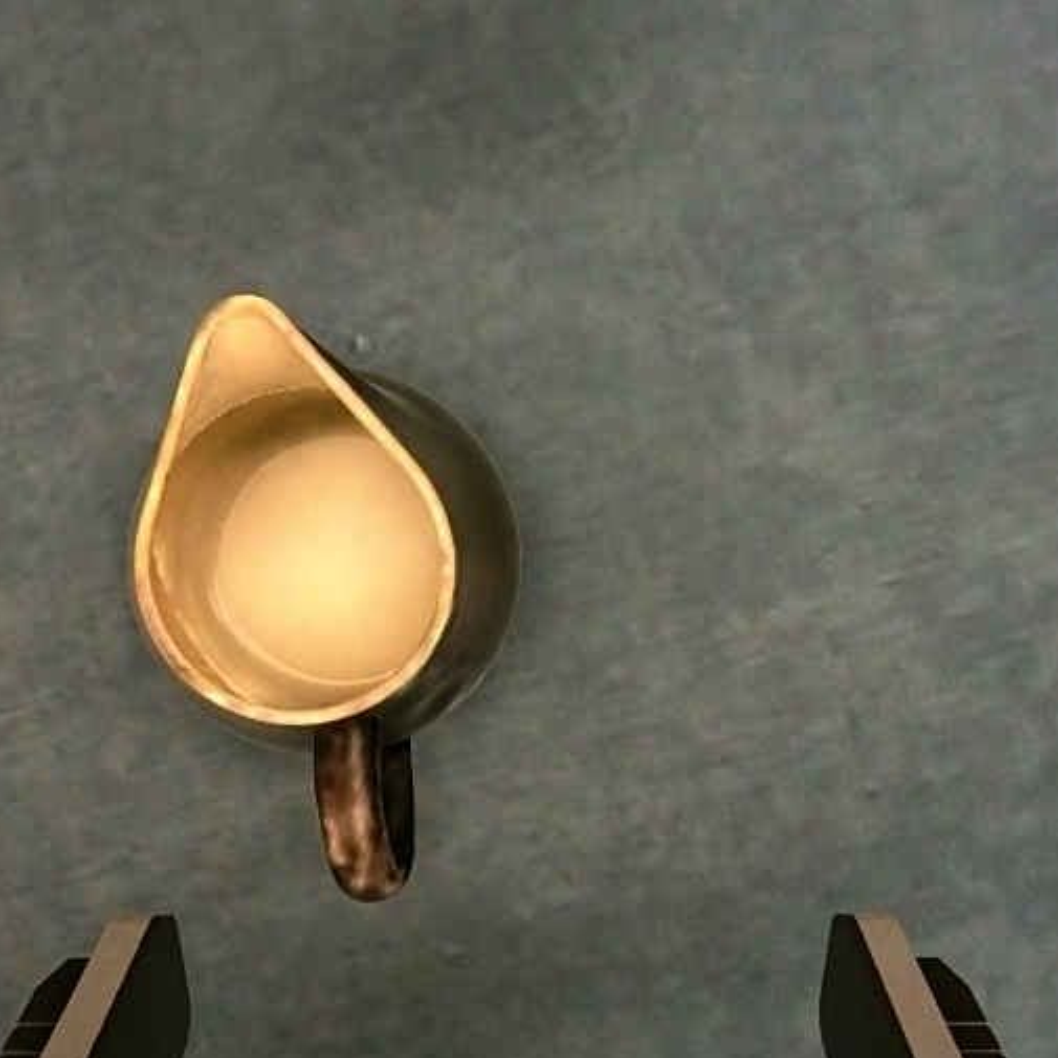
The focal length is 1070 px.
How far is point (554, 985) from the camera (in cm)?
28.2
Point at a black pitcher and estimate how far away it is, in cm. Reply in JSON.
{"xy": [357, 485], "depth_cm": 27.0}
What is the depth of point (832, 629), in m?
0.277
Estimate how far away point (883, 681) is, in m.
0.278
